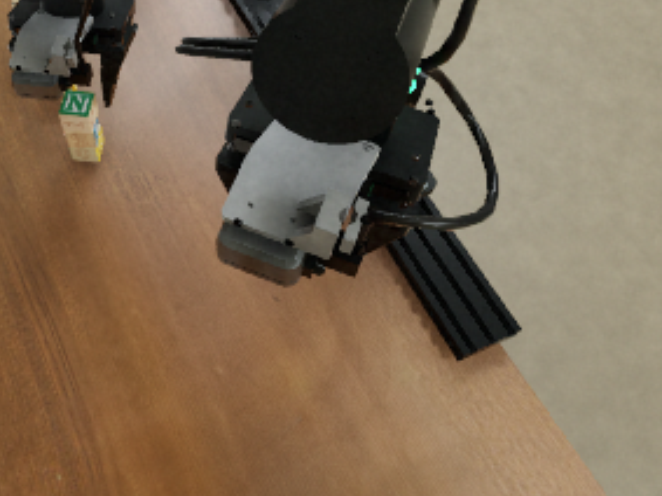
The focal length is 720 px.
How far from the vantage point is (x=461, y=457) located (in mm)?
667

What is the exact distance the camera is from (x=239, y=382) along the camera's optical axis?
0.66 metres

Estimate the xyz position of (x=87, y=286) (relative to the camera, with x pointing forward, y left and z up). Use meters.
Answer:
(0.670, 0.234, -0.039)

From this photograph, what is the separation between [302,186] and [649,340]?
141.0 cm

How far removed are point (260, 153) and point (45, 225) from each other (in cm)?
43.7

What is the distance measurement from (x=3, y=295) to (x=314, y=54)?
51.7 centimetres

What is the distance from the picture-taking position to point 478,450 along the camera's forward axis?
672 millimetres

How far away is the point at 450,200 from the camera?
65.27 inches

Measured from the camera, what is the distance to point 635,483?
4.806ft

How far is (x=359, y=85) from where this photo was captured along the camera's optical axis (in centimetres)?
25.6

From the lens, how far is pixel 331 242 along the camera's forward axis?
12.03 inches

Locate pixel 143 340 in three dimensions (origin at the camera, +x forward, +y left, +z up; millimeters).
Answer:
(658, 174, -87)

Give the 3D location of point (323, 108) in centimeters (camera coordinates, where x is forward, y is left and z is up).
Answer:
(26.5, 0.3, 5.1)

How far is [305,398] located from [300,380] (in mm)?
17

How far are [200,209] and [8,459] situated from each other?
0.966 ft

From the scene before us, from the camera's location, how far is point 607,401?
1521mm

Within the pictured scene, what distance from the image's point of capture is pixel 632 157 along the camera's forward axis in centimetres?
177.6
